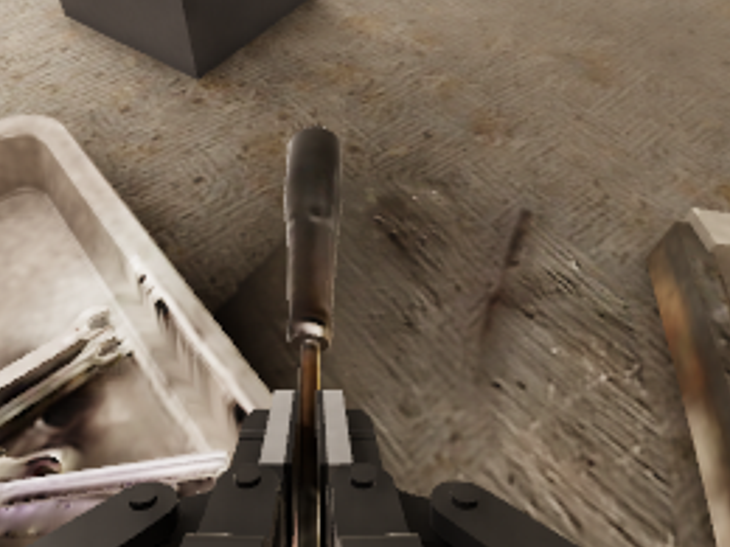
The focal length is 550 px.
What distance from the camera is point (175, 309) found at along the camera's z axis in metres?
0.231

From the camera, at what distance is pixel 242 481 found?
0.102 meters

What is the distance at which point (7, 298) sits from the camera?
258mm

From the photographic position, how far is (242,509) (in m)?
0.097

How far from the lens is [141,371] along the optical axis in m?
0.244

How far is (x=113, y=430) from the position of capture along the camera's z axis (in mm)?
228

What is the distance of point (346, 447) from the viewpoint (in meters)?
0.120

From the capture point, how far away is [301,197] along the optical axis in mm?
194
